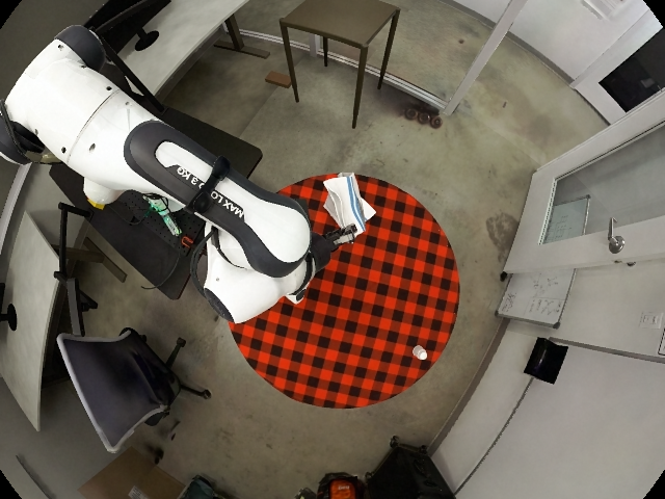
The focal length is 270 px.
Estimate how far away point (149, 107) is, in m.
0.913
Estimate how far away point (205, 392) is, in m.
1.569
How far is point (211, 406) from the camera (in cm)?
161.4
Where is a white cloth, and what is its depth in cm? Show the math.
Pixel: (338, 207)
Edge pixels: (332, 179), (362, 232)
Apparent size = sqrt((362 - 332)**2 + (232 - 179)**2) = 61 px
Real size ~ 14.0 cm
Distance from the camera = focal length * real size / apparent size = 270 * 14.0 / 61 = 62.0 cm
